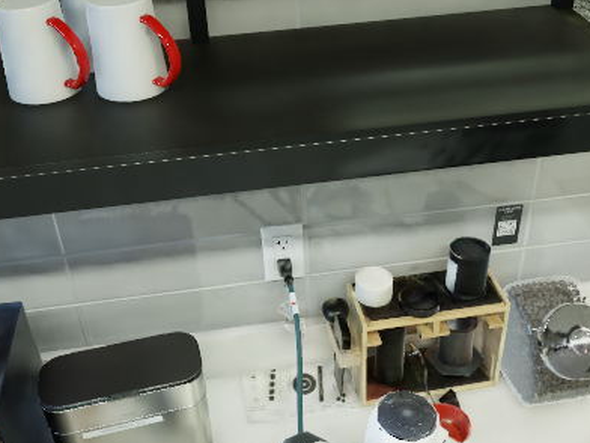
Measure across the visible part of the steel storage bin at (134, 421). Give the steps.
Actual size: about 23.6 cm
Opposite edges: (51, 433), (207, 396)
Apparent size = sqrt((207 - 51)^2 + (433 - 396)^2) = 160 px
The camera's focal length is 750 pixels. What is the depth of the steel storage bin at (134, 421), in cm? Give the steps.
Distance from the camera = focal length * actual size / apparent size = 750 * 23.6 / 160 = 110.6 cm
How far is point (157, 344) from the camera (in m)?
1.186
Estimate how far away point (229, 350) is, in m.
1.383
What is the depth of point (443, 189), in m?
1.264
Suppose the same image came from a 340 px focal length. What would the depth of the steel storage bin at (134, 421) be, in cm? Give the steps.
Distance from the camera = focal length * actual size / apparent size = 340 * 23.6 / 160 = 50.2 cm
